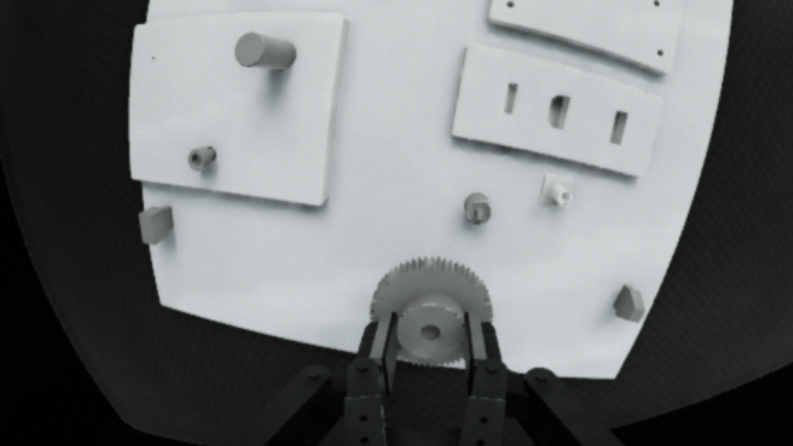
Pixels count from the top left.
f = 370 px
Query: Give me the side offset to the grey peg seen at <264, 52>, measured from the fingertips. Report lengths in mm.
Result: left 71 millimetres
Query: How far in front of the tool tip does the grey peg seen at <264, 52> sit along the approach axis, ignoring sideways offset? Report lengths in mm.
Result: 11 millimetres
Query: so is the grooved cylinder seen at <477, 215> left of the tool tip or what
(yes/no)
Result: no
Query: How much does the wrist need to advance for the fingertips to be even with the grey rectangular block seen at <161, 223>? Report lengths in mm.
Result: 45 millimetres
Query: does the gripper's pointing line pass within 50 millimetres of the grey angular block seen at <628, 295>
(yes/no)
Result: no
Query: How far must I push the gripper forward so the fingertips line up with the grey angular block seen at <628, 295>? Report lengths in mm.
Result: 47 millimetres
Query: What left/right and up/down correction puts the grey rectangular block seen at <161, 223> dead ahead of the jaws? Report lengths in mm.
Result: left 184 millimetres / up 43 millimetres
